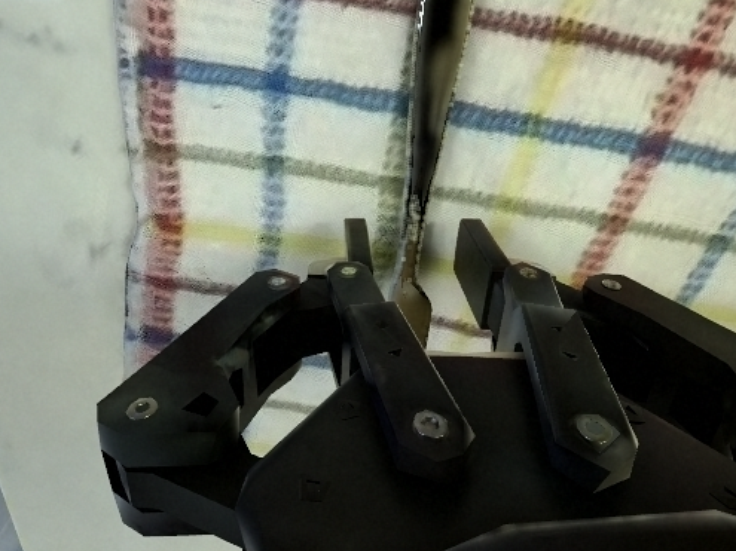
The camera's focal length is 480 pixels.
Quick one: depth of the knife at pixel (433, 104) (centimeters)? 15.6 centimeters
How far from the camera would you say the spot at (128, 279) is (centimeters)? 18.6 centimeters
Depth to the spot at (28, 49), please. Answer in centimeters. 14.4 centimeters
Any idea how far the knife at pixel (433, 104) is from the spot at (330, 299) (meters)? 0.077 meters
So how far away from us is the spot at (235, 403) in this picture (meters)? 0.082 meters
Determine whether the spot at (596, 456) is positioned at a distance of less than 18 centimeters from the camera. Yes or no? yes
